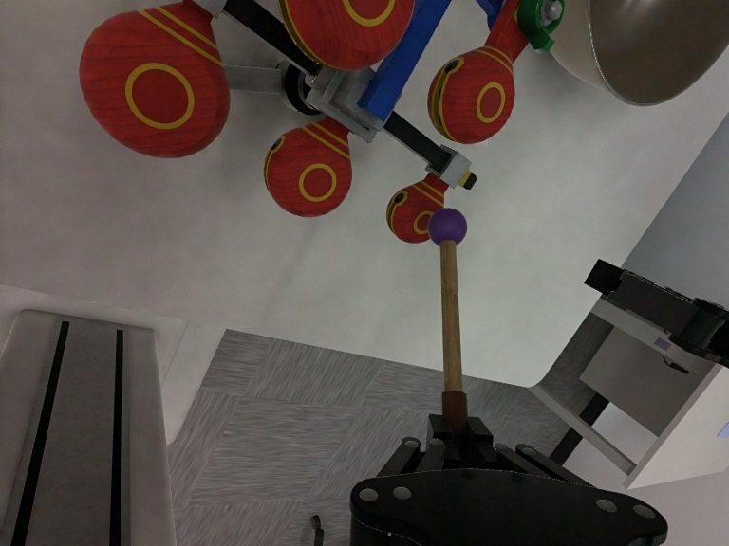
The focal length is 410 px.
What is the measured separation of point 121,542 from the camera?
0.403 metres

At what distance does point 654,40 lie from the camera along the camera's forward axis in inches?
15.68

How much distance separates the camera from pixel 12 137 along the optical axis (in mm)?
247

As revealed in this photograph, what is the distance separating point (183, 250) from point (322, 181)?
0.170 metres

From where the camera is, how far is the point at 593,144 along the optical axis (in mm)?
483

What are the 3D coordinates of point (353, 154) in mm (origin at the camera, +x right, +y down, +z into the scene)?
(-9, -101, 351)

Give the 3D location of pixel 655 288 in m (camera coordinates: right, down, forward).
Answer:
(0.151, 0.008, 0.215)

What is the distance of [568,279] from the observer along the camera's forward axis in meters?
0.583

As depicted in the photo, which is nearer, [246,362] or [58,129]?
[58,129]

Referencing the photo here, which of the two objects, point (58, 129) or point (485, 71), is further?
point (58, 129)

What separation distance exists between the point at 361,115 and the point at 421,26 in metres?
0.044

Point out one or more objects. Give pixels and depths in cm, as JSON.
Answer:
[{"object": "wing nut", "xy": [532, 14], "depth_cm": 18.1}, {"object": "largest block", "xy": [151, 89], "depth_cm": 15.5}, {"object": "mallet", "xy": [441, 233], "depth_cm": 22.1}, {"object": "smallest block", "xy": [426, 194], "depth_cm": 24.4}]

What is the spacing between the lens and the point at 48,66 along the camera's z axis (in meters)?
0.240

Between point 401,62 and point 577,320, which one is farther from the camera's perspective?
point 577,320

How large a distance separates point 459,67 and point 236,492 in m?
1.724

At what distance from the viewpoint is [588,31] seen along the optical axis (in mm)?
288

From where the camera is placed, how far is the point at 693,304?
0.648 feet

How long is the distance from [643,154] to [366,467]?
171.6cm
